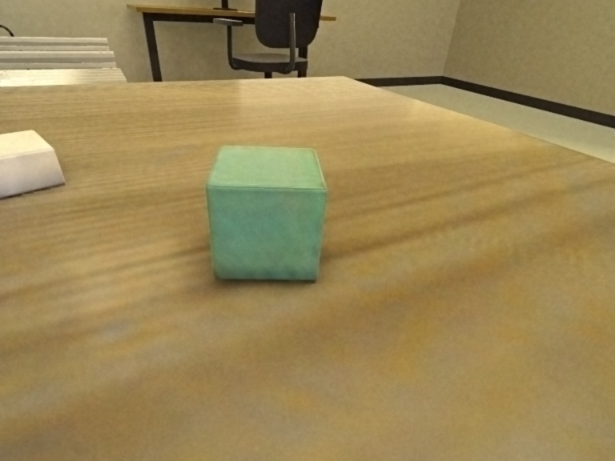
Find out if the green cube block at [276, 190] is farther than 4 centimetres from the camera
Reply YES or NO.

YES

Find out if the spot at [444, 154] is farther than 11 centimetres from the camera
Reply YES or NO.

YES

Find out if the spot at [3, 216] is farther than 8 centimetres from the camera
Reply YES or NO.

YES

